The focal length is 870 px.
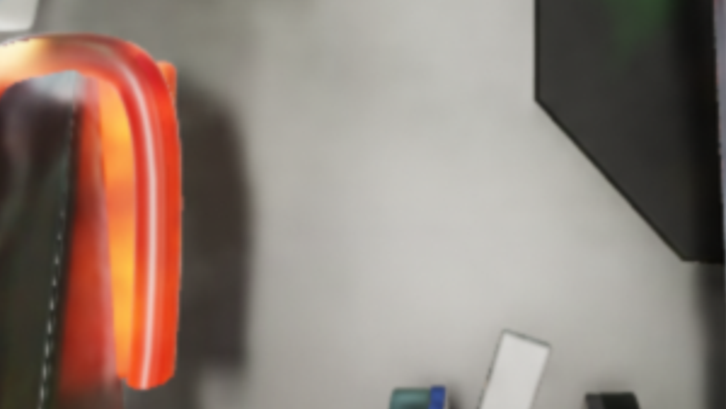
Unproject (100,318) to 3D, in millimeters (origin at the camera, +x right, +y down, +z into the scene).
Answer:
(-31, 13, 109)

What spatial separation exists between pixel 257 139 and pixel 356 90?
0.054 feet

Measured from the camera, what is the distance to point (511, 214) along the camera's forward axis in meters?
0.126

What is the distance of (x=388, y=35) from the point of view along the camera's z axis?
12.6 centimetres

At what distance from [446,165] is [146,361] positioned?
4.9cm

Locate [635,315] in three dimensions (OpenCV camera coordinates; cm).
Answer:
(4.0, 1.6, 12.5)

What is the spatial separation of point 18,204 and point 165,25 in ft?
0.126

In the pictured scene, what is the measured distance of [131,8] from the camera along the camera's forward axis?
5.21 inches

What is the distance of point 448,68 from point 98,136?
4.8 centimetres

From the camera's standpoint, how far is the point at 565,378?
127 millimetres

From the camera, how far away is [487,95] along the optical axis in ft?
0.410

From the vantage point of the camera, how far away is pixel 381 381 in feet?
0.433

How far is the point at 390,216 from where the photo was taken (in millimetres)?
129

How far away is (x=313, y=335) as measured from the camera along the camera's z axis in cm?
13.3

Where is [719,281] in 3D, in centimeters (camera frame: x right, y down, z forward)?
(5.2, 1.1, 12.2)

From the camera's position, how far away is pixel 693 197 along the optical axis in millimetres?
117
